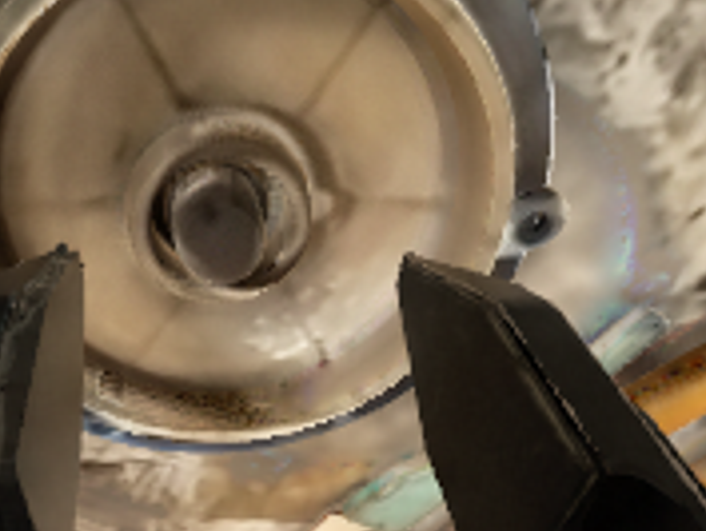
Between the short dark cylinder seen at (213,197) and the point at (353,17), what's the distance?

3.7 cm

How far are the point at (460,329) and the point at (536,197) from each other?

4.7 cm

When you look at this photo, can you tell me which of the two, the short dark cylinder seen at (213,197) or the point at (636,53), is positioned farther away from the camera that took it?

the point at (636,53)

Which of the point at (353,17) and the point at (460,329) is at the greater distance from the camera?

the point at (353,17)

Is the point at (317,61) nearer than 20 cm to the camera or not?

yes

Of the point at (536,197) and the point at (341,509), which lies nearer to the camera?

the point at (536,197)

